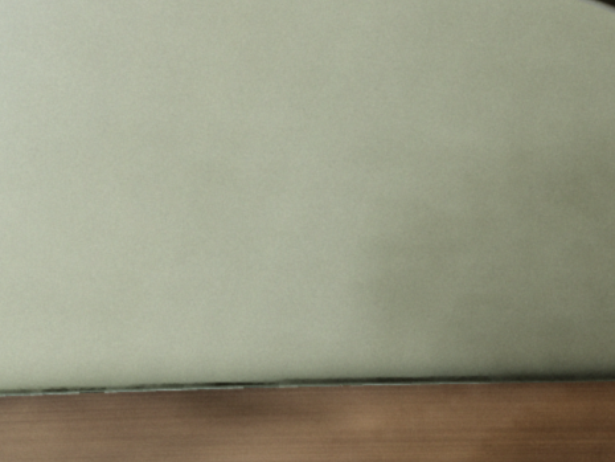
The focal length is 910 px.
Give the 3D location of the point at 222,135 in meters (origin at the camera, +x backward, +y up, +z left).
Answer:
(-0.137, 0.014, 0.012)

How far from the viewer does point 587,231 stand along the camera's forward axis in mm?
146

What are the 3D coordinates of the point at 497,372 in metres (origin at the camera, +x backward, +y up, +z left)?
(-0.165, -0.026, -0.035)

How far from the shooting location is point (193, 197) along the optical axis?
5.67 inches

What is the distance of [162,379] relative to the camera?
0.550 ft

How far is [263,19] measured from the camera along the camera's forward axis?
12.6cm

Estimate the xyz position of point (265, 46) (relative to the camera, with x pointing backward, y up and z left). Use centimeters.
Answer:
(-12.9, 2.6, 0.6)

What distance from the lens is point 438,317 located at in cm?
15.7

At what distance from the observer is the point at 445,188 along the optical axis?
0.142 metres

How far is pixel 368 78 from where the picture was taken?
131 mm

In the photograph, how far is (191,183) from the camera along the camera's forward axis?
0.142 metres

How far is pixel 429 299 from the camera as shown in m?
0.155
